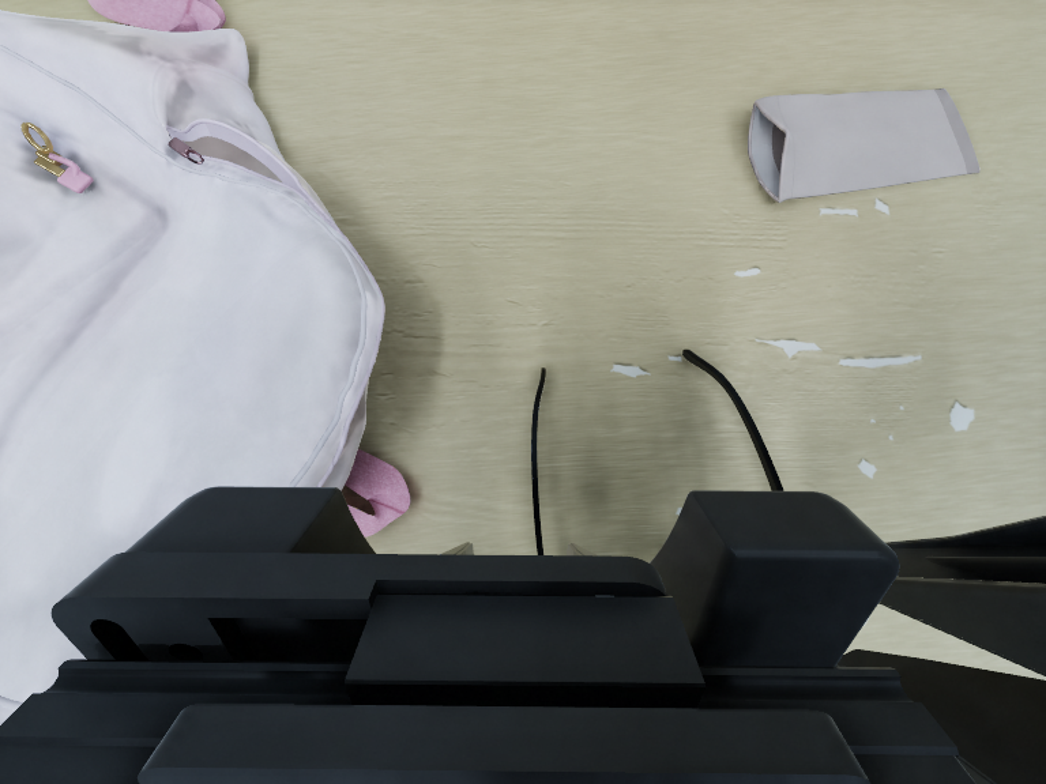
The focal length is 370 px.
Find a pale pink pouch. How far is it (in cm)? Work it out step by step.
Position in the image: (883, 131)
Endpoints: (747, 153), (962, 121)
Size in the image = √((962 - 747)² + (153 - 121)²) = 217 px
Real size ≈ 17.8 cm
Depth = focal length · real size / size in the image = 370 · 17.8 / 217 = 30.4 cm
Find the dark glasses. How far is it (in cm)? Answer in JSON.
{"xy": [715, 373], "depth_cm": 24.8}
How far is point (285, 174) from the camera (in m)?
0.24
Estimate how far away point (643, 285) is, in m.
0.29
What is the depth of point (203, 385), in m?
0.18
